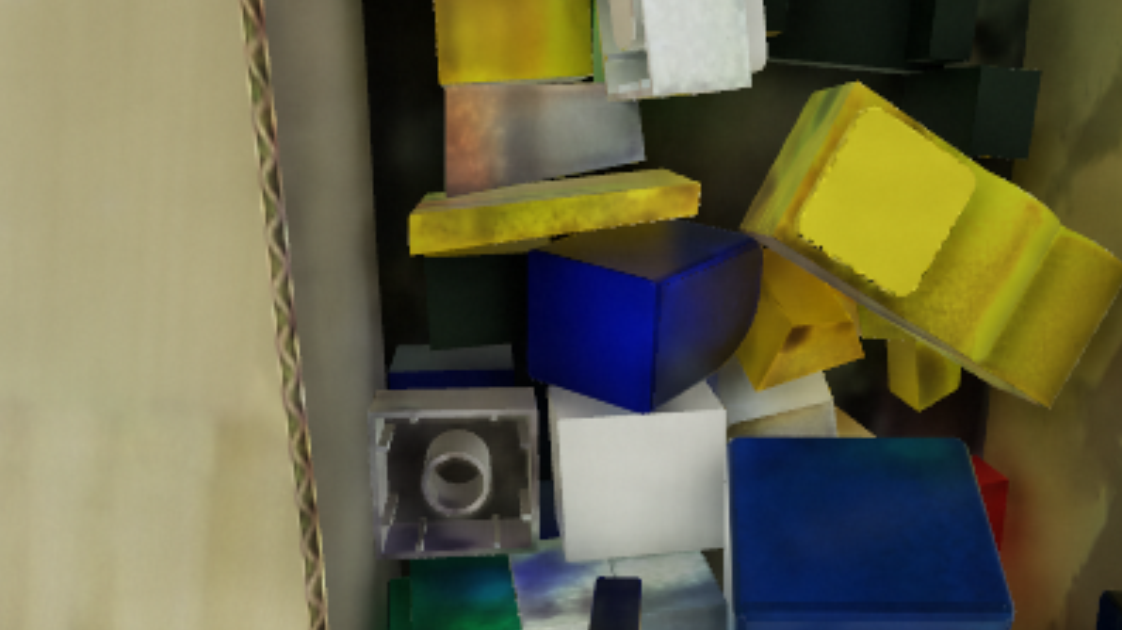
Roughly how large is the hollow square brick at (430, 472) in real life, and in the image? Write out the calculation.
Actual size ≈ 3.3 cm
Opposite edges: (370, 475), (536, 469)
Size in pixels = sqrt((536 - 370)^2 + (475 - 469)^2) = 166 px
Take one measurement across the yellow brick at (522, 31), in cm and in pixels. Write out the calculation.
Actual size ≈ 3.0 cm
Opposite edges: (435, 37), (590, 27)
Size in pixels = sqrt((590 - 435)^2 + (37 - 27)^2) = 155 px
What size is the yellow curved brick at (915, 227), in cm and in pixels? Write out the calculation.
Actual size ≈ 7.2 cm
Opposite edges: (782, 146), (1091, 335)
Size in pixels = sqrt((1091 - 782)^2 + (335 - 146)^2) = 362 px
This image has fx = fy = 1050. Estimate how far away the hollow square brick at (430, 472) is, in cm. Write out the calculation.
Depth = focal length * actual size / size in pixels = 1050 * 3.3 / 166 = 20.9 cm
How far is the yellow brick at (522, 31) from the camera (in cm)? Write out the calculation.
Depth = focal length * actual size / size in pixels = 1050 * 3.0 / 155 = 20.3 cm
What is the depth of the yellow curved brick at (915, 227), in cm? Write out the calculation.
Depth = focal length * actual size / size in pixels = 1050 * 7.2 / 362 = 20.9 cm
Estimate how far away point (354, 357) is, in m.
0.193
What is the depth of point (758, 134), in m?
0.248
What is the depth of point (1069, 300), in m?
0.206
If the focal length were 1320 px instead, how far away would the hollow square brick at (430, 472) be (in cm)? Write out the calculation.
Depth = focal length * actual size / size in pixels = 1320 * 3.3 / 166 = 26.2 cm
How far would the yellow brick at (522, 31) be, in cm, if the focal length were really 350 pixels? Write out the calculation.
Depth = focal length * actual size / size in pixels = 350 * 3.0 / 155 = 6.8 cm
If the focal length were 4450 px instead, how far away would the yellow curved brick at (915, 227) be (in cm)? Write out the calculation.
Depth = focal length * actual size / size in pixels = 4450 * 7.2 / 362 = 88.5 cm
